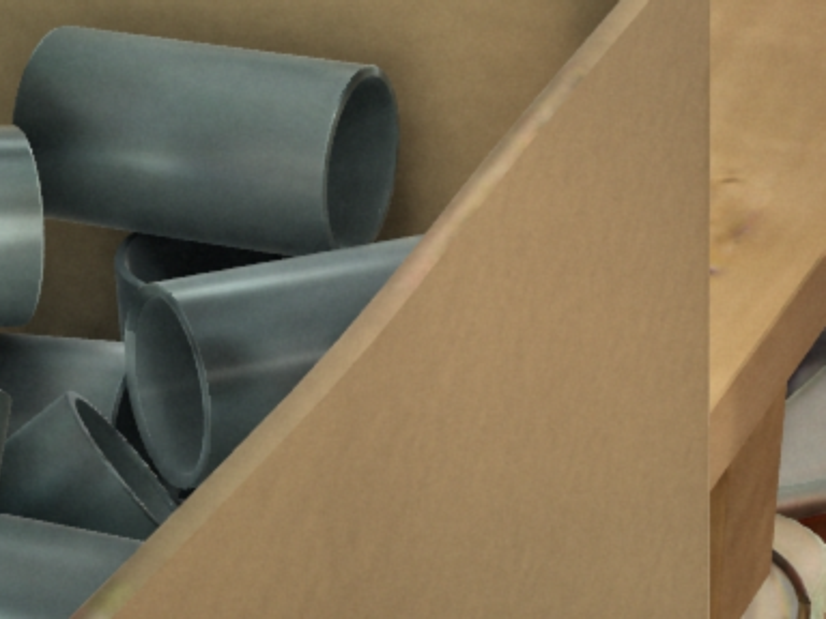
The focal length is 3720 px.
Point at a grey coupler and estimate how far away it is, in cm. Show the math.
Pixel: (168, 173)
Endpoints: (13, 118), (397, 169)
Apparent size = sqrt((397 - 13)^2 + (169 - 118)^2) = 387 px
True size: about 5.5 cm
Distance = focal length * true size / apparent size = 3720 * 5.5 / 387 = 52.9 cm
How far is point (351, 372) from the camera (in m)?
0.396
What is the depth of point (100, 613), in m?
0.350
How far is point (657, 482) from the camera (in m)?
0.514
